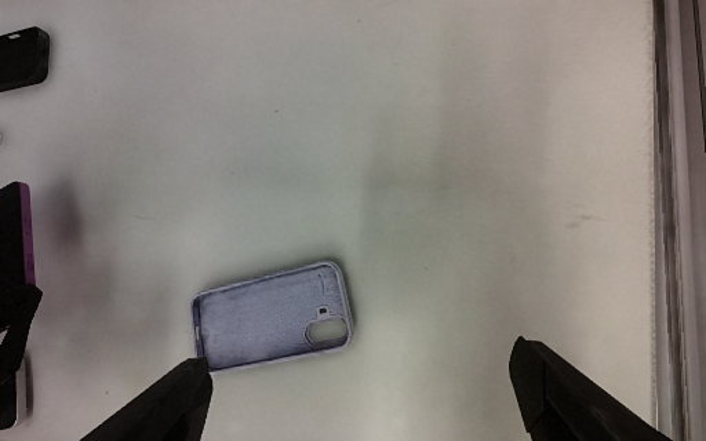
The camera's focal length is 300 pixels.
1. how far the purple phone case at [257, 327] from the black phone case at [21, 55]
49.6 cm
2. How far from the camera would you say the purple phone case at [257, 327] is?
28.2 cm
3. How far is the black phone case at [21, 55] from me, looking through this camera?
40.8 cm
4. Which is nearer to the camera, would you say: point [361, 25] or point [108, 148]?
Point [361, 25]
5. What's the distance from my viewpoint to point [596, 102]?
25.0 cm
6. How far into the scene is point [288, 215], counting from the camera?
29.5 cm
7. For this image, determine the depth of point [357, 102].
29.6 cm
